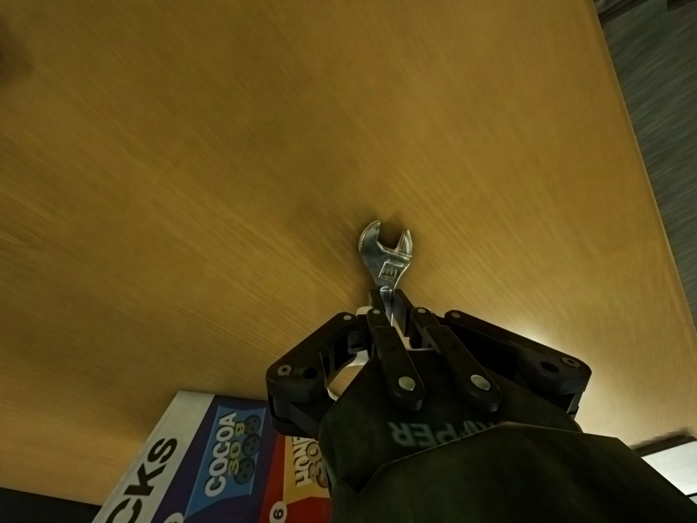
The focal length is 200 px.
the silver adjustable wrench located at (377, 252) or pixel (295, 372) farther away ... the silver adjustable wrench located at (377, 252)
camera proximity pixel (367, 357) vs pixel (580, 395) ... pixel (580, 395)
nearer of pixel (386, 79) and pixel (677, 368) ... pixel (386, 79)
straight-line distance pixel (580, 395) to the silver adjustable wrench located at (377, 252) ... 5 inches
pixel (552, 292) distance to camera ... 7 inches
pixel (279, 353) distance from lens ... 8 inches
